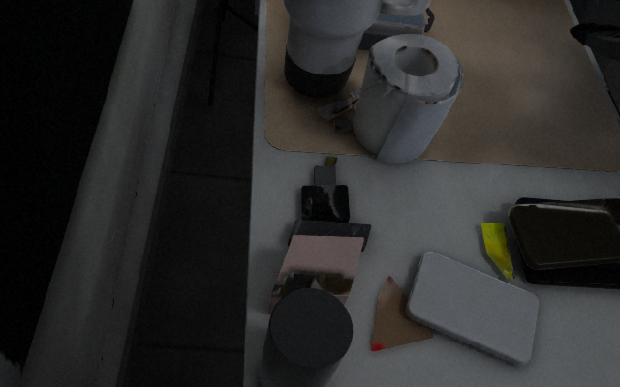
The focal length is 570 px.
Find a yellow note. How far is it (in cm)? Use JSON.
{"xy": [494, 249], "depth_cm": 56.3}
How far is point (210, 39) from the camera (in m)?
1.76
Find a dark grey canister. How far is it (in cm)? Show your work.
Pixel: (306, 353)
Opposite edges: (265, 337), (352, 337)
Apparent span = 352 − 265 = 87 px
Real span ≈ 6.0 cm
Distance from the camera = focal length × real span / apparent span = 570 × 6.0 / 87 = 39.3 cm
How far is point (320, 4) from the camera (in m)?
0.53
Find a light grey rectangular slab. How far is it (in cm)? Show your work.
Pixel: (472, 296)
Opposite edges: (413, 282), (534, 333)
Apparent span = √((534 − 413)² + (333 − 282)²) = 131 px
Real span ≈ 11.5 cm
Distance from the camera = focal length × real span / apparent span = 570 × 11.5 / 131 = 50.0 cm
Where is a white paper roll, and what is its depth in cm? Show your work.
Pixel: (392, 106)
Opposite edges: (393, 162), (424, 34)
Apparent span = √((424 − 393)² + (162 − 34)²) = 132 px
Real span ≈ 13.2 cm
Distance from the camera = focal length × real span / apparent span = 570 × 13.2 / 132 = 57.0 cm
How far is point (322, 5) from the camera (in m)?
0.53
